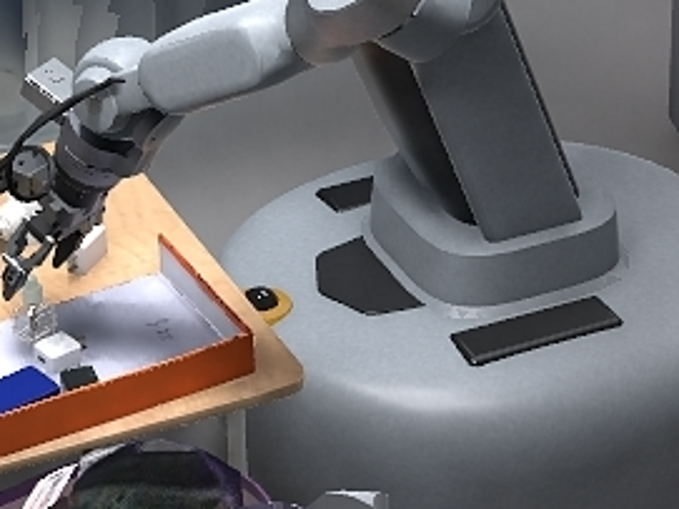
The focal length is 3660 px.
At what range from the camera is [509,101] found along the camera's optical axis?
3743 mm

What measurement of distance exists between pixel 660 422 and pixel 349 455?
324 mm

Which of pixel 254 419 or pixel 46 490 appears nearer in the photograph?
pixel 46 490

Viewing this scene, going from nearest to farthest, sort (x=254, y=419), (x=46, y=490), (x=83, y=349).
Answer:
(x=46, y=490), (x=83, y=349), (x=254, y=419)

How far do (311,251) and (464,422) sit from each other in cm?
32.3

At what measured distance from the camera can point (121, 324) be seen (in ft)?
12.083

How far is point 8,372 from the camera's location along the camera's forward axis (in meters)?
3.615

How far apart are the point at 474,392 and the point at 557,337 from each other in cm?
11.8

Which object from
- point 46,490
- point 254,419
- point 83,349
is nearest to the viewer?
point 46,490

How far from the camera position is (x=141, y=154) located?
343.4cm

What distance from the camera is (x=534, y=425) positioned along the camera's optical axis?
3746 millimetres

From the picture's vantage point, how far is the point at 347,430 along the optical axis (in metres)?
3.768

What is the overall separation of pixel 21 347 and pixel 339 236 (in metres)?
0.472

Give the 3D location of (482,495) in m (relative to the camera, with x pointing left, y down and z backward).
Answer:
(-0.147, 0.248, -3.768)

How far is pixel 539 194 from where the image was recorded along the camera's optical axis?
3819 millimetres

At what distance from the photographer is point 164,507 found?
320.0 cm

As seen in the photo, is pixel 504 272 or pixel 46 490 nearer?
pixel 46 490

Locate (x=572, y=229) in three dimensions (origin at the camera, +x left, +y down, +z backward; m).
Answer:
(-0.245, -0.026, -3.849)

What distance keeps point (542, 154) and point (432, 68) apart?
183 millimetres

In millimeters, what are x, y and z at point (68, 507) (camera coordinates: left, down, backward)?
(238, 222, -3211)

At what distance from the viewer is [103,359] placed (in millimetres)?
3630

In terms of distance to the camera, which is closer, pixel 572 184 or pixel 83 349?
pixel 83 349

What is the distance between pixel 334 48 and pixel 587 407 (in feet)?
2.230
